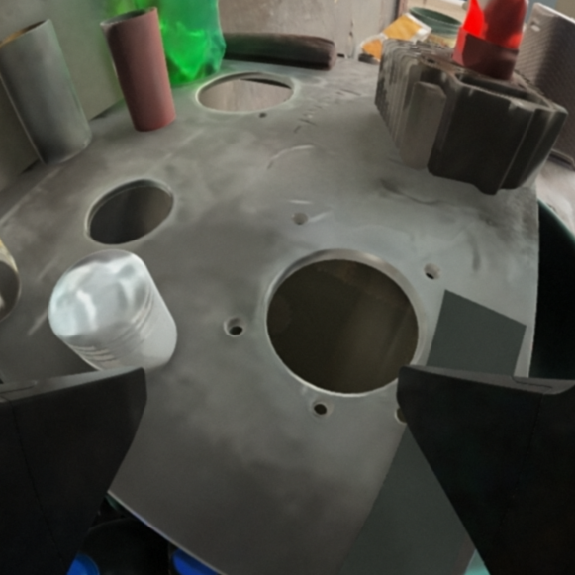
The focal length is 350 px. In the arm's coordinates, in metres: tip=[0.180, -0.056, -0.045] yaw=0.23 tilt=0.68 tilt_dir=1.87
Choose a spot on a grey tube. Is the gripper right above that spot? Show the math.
Grey tube: pixel (47, 126)
Spot straight below the gripper: (275, 426)
Error right in the image ≈ -0.172 m
Error up in the image ≈ 0.204 m
Image right, in the arm's axes = (cos(yaw), sin(yaw)) = (cos(0.23), sin(0.23)) = (0.974, 0.228)
Image up, in the arm's axes = (-sin(yaw), cos(yaw)) = (-0.228, 0.974)
Move = error right × image right + error up × image up = -0.172 × (0.974, 0.228) + 0.204 × (-0.228, 0.974) = (-0.214, 0.159) m
Goal = tip + move = (0.180, -0.056) + (-0.214, 0.159) = (-0.034, 0.103) m
Distance to move = √((-0.214)² + 0.159²) = 0.267 m
Lined up (within 0.02 m)? 0.267 ≥ 0.02, so no
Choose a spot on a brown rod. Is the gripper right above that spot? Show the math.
Brown rod: pixel (245, 50)
Spot straight below the gripper: (275, 426)
Error right in the image ≈ -0.019 m
Error up in the image ≈ 0.376 m
Image right, in the arm's axes = (cos(yaw), sin(yaw)) = (cos(0.23), sin(0.23)) = (0.974, 0.228)
Image up, in the arm's axes = (-sin(yaw), cos(yaw)) = (-0.228, 0.974)
Move = error right × image right + error up × image up = -0.019 × (0.974, 0.228) + 0.376 × (-0.228, 0.974) = (-0.104, 0.362) m
Goal = tip + move = (0.180, -0.056) + (-0.104, 0.362) = (0.076, 0.306) m
Distance to move = √((-0.104)² + 0.362²) = 0.377 m
Lined up (within 0.02 m)? 0.377 ≥ 0.02, so no
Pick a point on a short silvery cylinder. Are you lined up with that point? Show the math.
Short silvery cylinder: pixel (95, 324)
Spot straight below the gripper: (275, 426)
Error right in the image ≈ -0.064 m
Error up in the image ≈ 0.026 m
Image right, in the arm's axes = (cos(yaw), sin(yaw)) = (cos(0.23), sin(0.23)) = (0.974, 0.228)
Image up, in the arm's axes = (-sin(yaw), cos(yaw)) = (-0.228, 0.974)
Move = error right × image right + error up × image up = -0.064 × (0.974, 0.228) + 0.026 × (-0.228, 0.974) = (-0.068, 0.011) m
Goal = tip + move = (0.180, -0.056) + (-0.068, 0.011) = (0.112, -0.045) m
Distance to move = √((-0.068)² + 0.011²) = 0.069 m
Lined up (within 0.02 m)? 0.069 ≥ 0.02, so no
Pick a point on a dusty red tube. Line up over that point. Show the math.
Dusty red tube: pixel (136, 53)
Spot straight below the gripper: (275, 426)
Error right in the image ≈ -0.092 m
Error up in the image ≈ 0.229 m
Image right, in the arm's axes = (cos(yaw), sin(yaw)) = (cos(0.23), sin(0.23)) = (0.974, 0.228)
Image up, in the arm's axes = (-sin(yaw), cos(yaw)) = (-0.228, 0.974)
Move = error right × image right + error up × image up = -0.092 × (0.974, 0.228) + 0.229 × (-0.228, 0.974) = (-0.142, 0.202) m
Goal = tip + move = (0.180, -0.056) + (-0.142, 0.202) = (0.038, 0.146) m
Distance to move = √((-0.142)² + 0.202²) = 0.247 m
Lined up before moving (within 0.02 m)? 0.247 ≥ 0.02, so no
